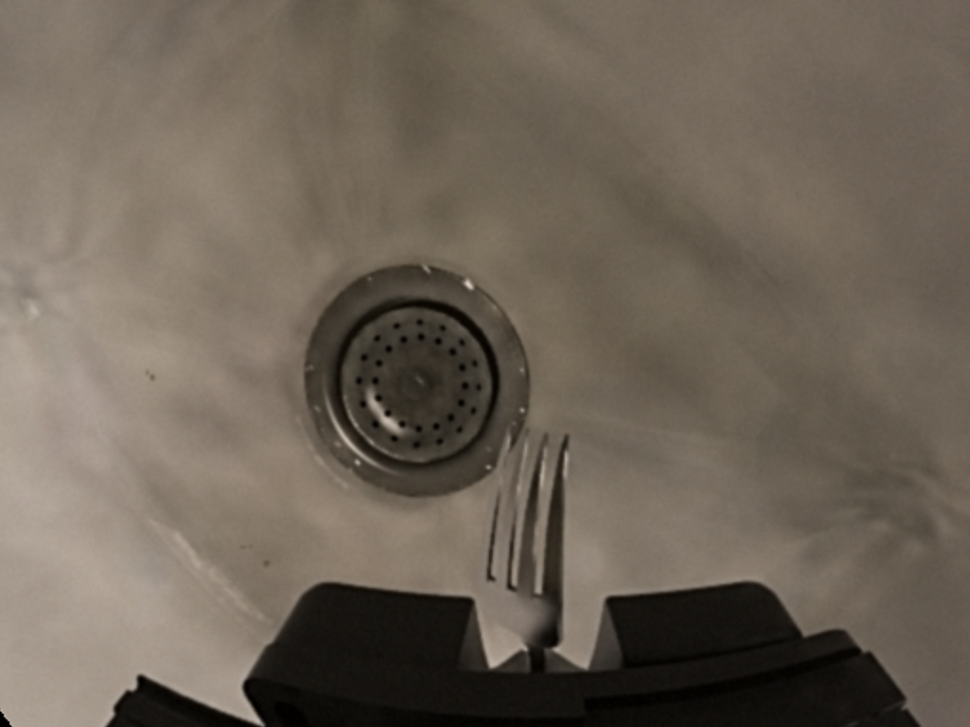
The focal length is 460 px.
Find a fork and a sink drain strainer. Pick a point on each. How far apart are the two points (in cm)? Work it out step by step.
Fork: pixel (543, 625), depth ~ 10.9 cm
Sink drain strainer: pixel (440, 385), depth ~ 24.3 cm
Difference in the image plane ~ 7.6 cm
Depth difference = 24.3 - 10.9 = 13.4 cm
Straight-line distance = sqrt(difference in the image plane**2 + depth difference**2) = sqrt(7.6**2 + 13.4**2) = 15.4 cm
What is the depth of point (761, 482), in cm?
21.2
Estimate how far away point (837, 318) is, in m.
0.179
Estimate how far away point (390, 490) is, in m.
0.217
